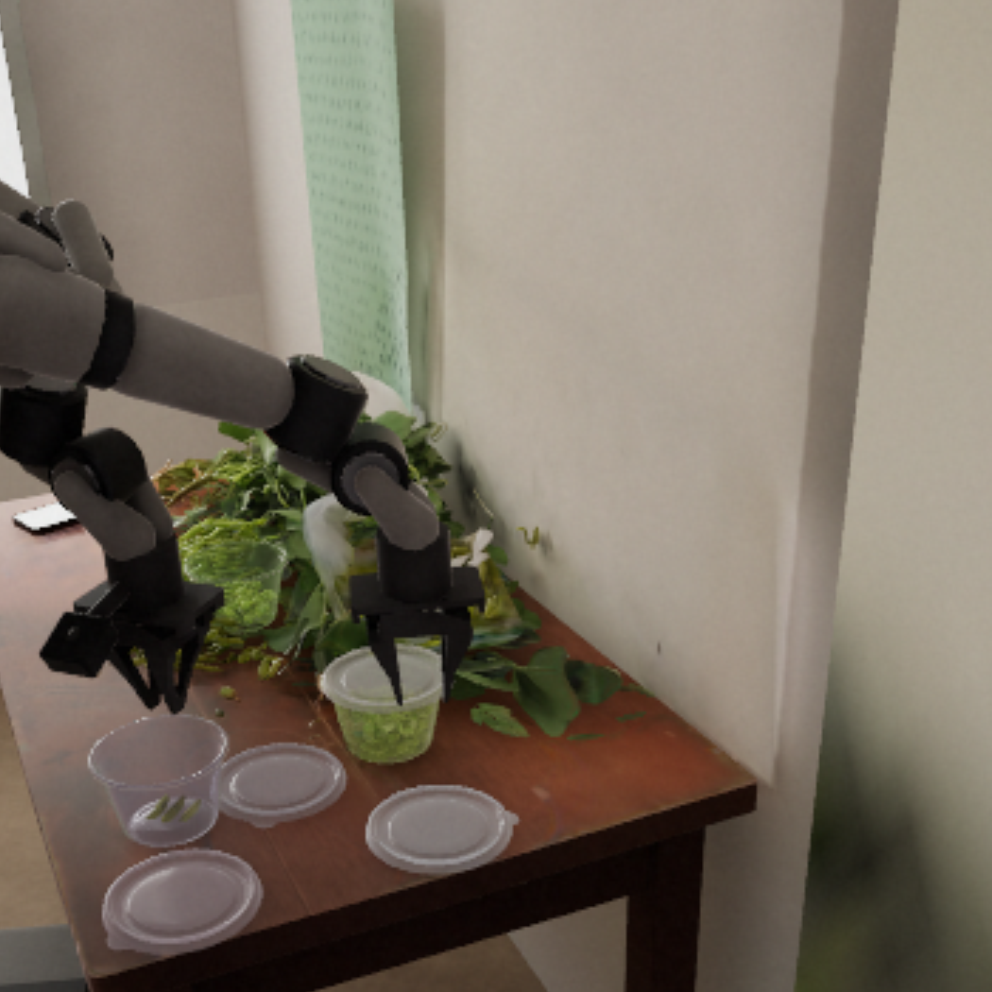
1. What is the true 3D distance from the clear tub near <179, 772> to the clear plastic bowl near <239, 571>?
40.0 centimetres
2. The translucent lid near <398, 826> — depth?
108.8 centimetres
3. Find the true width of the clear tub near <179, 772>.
9.9 centimetres
